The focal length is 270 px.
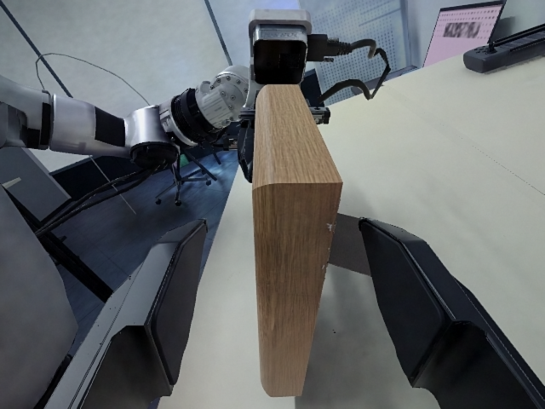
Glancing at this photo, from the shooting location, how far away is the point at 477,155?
365 millimetres

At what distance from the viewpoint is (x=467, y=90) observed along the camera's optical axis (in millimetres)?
534

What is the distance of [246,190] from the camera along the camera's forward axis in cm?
53.3

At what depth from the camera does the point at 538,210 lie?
0.869ft

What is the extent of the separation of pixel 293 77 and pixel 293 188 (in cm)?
18.1

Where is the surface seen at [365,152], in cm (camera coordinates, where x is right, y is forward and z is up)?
(16.6, 48.1, 9.2)

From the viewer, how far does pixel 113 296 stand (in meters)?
0.066

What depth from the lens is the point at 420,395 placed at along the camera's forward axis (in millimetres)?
184

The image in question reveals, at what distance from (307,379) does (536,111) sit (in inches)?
19.25

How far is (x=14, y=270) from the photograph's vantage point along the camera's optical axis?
0.802 feet

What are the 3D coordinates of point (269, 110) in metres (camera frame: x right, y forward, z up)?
(-0.001, 0.135, 0.047)

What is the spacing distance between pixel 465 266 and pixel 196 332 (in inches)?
10.94

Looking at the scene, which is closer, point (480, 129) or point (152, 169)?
point (152, 169)

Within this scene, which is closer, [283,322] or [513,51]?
[283,322]

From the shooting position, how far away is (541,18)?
2.327ft

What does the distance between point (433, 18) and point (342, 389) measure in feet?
5.285

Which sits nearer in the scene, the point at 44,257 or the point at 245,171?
the point at 245,171
